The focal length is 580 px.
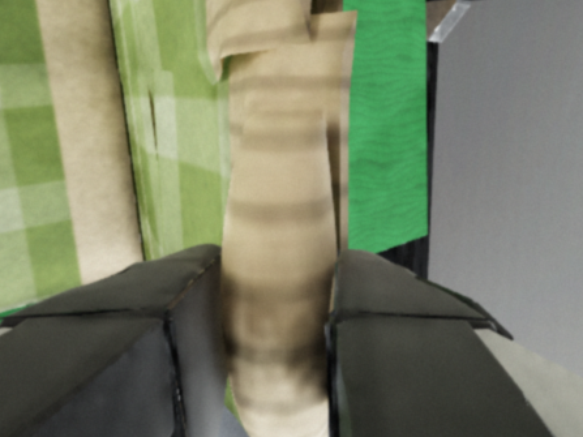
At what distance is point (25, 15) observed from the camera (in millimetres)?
196

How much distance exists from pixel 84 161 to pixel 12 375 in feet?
0.627

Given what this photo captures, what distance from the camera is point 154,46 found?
0.140 m

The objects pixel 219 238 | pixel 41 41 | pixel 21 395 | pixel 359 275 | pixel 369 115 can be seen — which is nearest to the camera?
pixel 21 395

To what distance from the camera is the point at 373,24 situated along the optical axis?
12.50 inches

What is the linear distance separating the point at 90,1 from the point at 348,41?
0.164 m

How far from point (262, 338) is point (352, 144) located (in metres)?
0.270

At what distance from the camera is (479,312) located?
46 millimetres

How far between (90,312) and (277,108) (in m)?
0.036

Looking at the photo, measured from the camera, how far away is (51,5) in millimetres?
200

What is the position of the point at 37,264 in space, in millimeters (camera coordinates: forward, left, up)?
(210, 88, -16)

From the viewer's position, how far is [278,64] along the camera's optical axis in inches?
3.04

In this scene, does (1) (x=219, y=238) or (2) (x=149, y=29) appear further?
(2) (x=149, y=29)

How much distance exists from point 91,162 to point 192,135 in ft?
0.335

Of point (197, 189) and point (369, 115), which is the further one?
point (369, 115)

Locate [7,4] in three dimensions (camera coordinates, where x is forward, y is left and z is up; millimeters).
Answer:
(192, 91, 69)

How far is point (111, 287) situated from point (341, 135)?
0.034 metres

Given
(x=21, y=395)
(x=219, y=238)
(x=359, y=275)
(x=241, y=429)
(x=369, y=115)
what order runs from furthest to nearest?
(x=241, y=429) > (x=369, y=115) > (x=219, y=238) > (x=359, y=275) > (x=21, y=395)

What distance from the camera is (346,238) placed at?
77 millimetres

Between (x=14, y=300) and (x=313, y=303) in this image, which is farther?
(x=14, y=300)

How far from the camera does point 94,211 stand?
0.220m

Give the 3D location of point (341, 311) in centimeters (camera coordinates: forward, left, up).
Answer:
(4.7, -0.4, -0.8)

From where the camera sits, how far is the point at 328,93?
0.241ft
